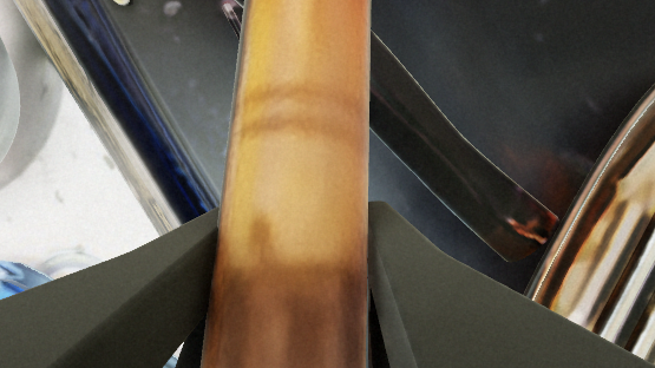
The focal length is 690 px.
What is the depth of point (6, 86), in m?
0.40
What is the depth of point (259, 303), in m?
0.08
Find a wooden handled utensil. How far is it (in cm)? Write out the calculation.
Location: (316, 234)
Edges: (223, 177), (368, 179)
Size in pixels = √((368 − 223)² + (179 − 177)²) = 145 px
Real size ≈ 1.9 cm
Distance = focal length × real size ÷ size in pixels = 690 × 1.9 ÷ 145 = 9.0 cm
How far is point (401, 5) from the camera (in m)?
0.33
